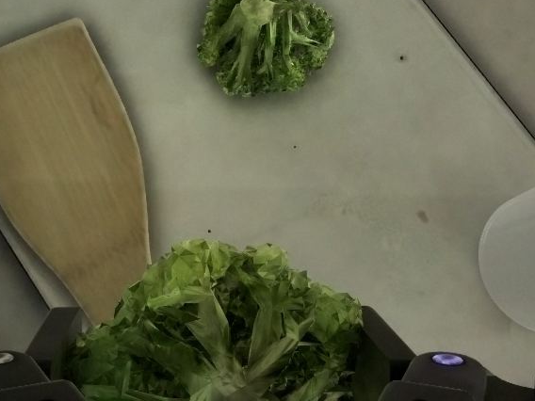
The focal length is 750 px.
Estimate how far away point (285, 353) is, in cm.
14.6
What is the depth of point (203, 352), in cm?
15.5
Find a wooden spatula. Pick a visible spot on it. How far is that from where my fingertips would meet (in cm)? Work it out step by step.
Where the fingertips would meet: at (210, 347), depth ≈ 17.4 cm
Wooden spatula: at (56, 186), depth ≈ 30.9 cm
Forward = object depth - fingertip depth = 30.9 - 17.4 = 13.5 cm
Right of the fingertips ≈ -5.9 cm
Down from the fingertips ≈ -2.7 cm
Distance = sqrt(forward^2 + right^2 + down^2) = sqrt(13.5^2 + (-5.9)^2 + (-2.7)^2) = 15.0 cm
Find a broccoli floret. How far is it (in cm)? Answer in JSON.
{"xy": [242, 23], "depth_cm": 30.9}
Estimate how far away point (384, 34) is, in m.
0.340
